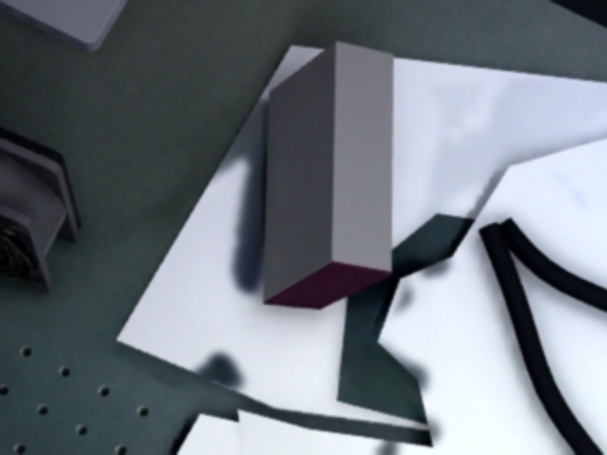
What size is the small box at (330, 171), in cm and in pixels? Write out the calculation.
Actual size ≈ 14.7 cm
Edges: (326, 306), (334, 42)
Size in the image = √((334 − 326)² + (306 − 42)²) = 264 px
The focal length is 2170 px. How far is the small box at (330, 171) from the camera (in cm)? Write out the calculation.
Distance from the camera = focal length × actual size ÷ size in the image = 2170 × 14.7 ÷ 264 = 120.8 cm
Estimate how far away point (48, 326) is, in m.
1.225
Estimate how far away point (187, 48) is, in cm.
128.6
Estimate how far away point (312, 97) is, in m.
1.211
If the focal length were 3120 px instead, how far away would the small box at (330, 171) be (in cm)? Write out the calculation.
Distance from the camera = focal length × actual size ÷ size in the image = 3120 × 14.7 ÷ 264 = 173.7 cm
